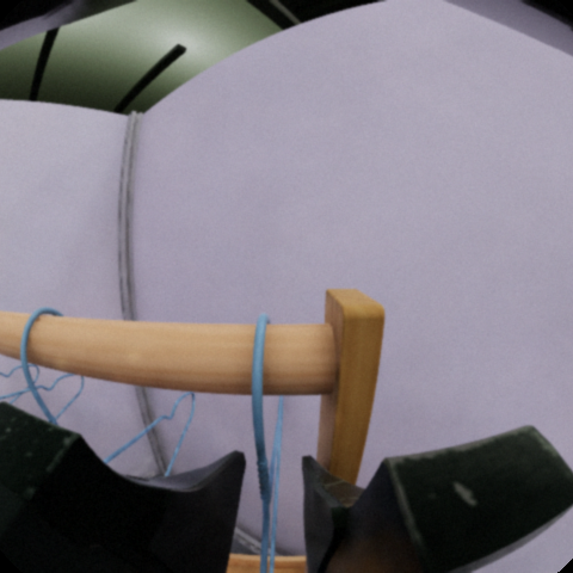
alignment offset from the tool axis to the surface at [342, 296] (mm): right by 28, up by 72
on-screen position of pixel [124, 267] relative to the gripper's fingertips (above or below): above
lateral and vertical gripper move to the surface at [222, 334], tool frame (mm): left by 16, up by 59
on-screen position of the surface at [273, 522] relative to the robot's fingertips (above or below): below
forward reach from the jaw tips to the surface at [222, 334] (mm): 6
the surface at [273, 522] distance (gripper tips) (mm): 144
